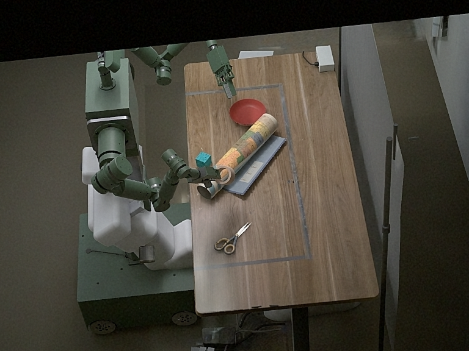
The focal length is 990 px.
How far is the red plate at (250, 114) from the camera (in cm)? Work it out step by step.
Real size: about 15.4 cm
Opposite edges: (235, 121), (258, 100)
Size in pixels = sqrt((258 - 235)^2 + (121 - 100)^2) = 31 px
Depth = focal length * real size / size in pixels = 990 * 15.4 / 31 = 491.8 cm
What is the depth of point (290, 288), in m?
4.001
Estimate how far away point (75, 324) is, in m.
5.000
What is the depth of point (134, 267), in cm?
481.4
